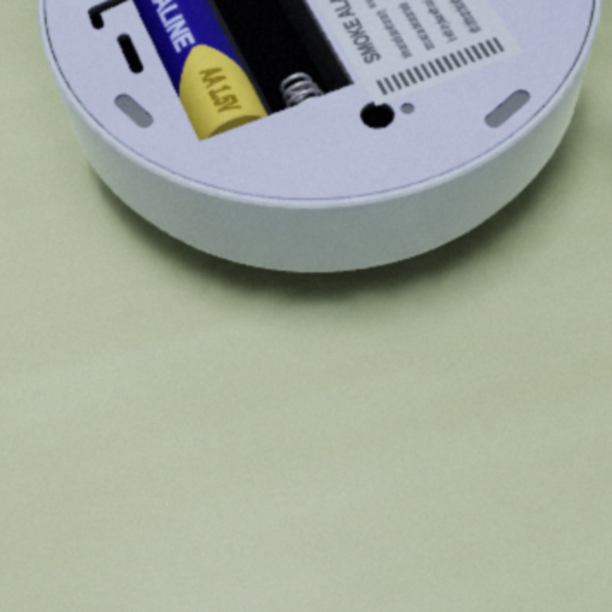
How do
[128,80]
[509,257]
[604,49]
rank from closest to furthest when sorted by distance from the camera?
[128,80] → [509,257] → [604,49]

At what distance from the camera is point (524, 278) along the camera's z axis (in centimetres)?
21.1

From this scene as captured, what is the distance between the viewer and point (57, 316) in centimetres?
21.1

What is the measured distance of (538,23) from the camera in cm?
19.3

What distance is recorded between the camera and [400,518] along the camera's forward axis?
7.51 inches

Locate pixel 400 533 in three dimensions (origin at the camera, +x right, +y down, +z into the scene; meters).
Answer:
(0.016, 0.038, 0.189)

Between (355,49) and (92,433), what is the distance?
0.083 meters

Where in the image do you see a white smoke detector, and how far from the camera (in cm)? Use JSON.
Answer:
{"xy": [409, 121], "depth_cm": 18.5}

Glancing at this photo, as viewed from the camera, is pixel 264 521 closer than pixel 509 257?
Yes

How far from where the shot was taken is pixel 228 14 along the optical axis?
0.712ft

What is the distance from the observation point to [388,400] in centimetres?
20.0

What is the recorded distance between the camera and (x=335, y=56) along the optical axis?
7.63 inches

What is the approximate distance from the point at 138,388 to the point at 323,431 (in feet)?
0.114

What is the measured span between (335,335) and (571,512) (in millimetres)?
52

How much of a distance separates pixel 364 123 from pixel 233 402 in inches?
2.18

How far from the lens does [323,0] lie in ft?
0.648

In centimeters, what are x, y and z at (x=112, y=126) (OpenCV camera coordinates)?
(-3.3, -3.1, 18.7)
